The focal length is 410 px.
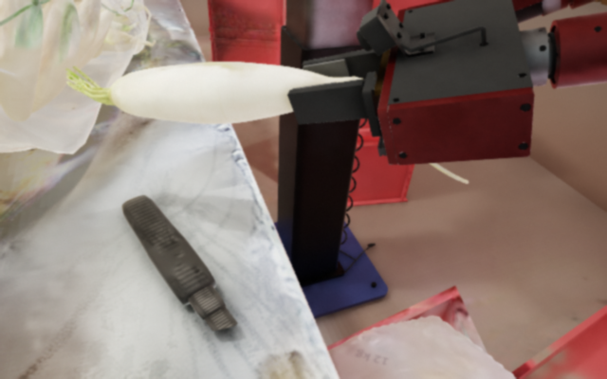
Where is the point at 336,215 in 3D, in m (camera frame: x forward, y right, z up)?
(1.179, 0.094, -0.075)

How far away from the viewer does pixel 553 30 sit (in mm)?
273

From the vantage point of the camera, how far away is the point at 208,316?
30.9 cm

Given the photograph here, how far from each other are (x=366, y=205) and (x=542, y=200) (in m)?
0.770

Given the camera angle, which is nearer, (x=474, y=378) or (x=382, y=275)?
(x=474, y=378)

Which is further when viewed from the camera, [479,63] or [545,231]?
[545,231]

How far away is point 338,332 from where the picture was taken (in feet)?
3.985

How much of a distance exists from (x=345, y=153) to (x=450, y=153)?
798mm

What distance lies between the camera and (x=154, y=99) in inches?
13.49

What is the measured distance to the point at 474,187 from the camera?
1.809 metres

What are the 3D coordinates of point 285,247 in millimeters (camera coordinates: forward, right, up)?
(1282, -55, -182)

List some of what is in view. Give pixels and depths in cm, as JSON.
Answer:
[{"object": "black utility knife", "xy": [155, 227], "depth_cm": 37.0}, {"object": "white radish", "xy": [229, 84], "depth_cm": 32.2}]

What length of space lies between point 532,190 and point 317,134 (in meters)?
1.292

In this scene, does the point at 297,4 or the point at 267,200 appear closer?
the point at 297,4

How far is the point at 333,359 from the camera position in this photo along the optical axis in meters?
0.748

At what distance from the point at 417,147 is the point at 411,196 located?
1.527 m

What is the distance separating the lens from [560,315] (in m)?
1.302

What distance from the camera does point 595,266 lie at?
147.6cm
